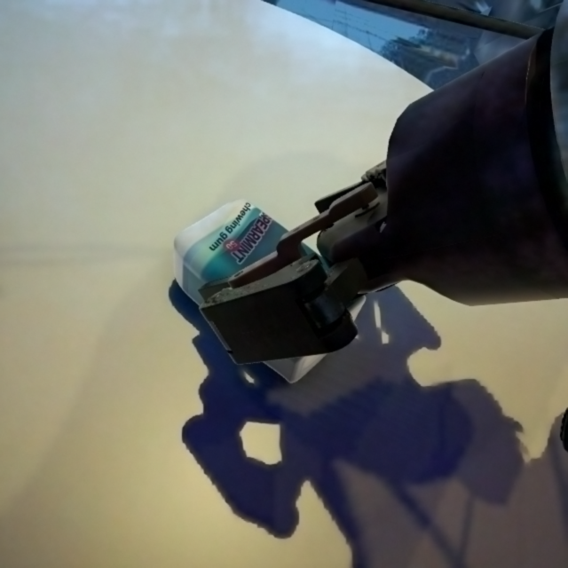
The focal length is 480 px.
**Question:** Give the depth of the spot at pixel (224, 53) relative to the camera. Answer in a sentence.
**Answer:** The distance from the camera to the spot at pixel (224, 53) comes out to 47.0 centimeters.

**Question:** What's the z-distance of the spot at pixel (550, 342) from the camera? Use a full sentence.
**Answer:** Measured from the camera, the spot at pixel (550, 342) is 29.4 centimeters away.

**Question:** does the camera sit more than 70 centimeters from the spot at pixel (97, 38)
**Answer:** no

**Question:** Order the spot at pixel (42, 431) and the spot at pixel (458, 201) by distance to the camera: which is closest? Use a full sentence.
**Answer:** Checking the spot at pixel (42, 431) against the spot at pixel (458, 201), the one with less depth is the spot at pixel (458, 201).

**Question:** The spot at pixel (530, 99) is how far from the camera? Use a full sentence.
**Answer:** The distance from the camera to the spot at pixel (530, 99) is 11.4 centimeters.

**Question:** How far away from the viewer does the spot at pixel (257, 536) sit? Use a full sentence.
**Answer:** The camera depth at the spot at pixel (257, 536) is 19.5 centimeters.

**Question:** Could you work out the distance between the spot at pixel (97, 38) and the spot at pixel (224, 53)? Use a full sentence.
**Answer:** The actual distance between the spot at pixel (97, 38) and the spot at pixel (224, 53) is close to 11.8 centimeters.

